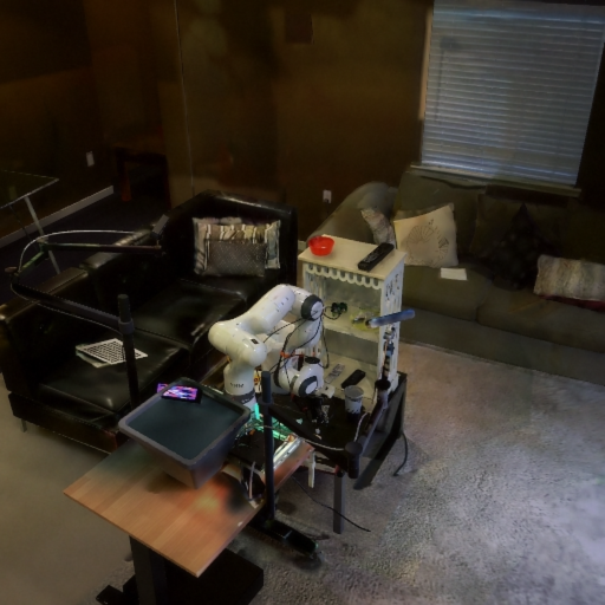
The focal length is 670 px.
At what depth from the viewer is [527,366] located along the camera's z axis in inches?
160.14

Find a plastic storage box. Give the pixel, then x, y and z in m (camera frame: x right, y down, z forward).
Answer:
[201,450], at (-0.326, 0.478, 2.173)

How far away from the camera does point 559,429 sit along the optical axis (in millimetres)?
3657

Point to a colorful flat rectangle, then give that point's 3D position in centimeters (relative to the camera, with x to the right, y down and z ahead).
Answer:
(179, 392), at (-44.2, 32.4, 241.4)

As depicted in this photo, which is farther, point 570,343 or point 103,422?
point 570,343

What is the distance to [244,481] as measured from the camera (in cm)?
237.5

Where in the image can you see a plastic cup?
[353,410]

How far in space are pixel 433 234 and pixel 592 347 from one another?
123.3 centimetres

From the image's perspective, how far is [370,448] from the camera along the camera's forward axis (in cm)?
354.0

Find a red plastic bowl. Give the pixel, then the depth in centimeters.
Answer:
(321, 240), 303.7 centimeters

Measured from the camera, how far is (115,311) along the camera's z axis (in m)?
3.88

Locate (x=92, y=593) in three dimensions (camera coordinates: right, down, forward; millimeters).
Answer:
(-874, 1213, 2809)

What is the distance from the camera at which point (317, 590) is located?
9.177 feet

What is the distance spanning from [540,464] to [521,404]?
0.49 m

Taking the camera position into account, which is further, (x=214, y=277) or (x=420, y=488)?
(x=214, y=277)

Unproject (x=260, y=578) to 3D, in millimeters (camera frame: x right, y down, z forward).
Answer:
(-169, 1112, 2717)

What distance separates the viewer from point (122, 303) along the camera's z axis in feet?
7.68

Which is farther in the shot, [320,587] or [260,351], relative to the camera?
[320,587]

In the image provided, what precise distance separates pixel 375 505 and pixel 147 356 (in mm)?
1423

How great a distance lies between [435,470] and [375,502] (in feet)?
1.28

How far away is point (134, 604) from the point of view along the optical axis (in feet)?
8.56
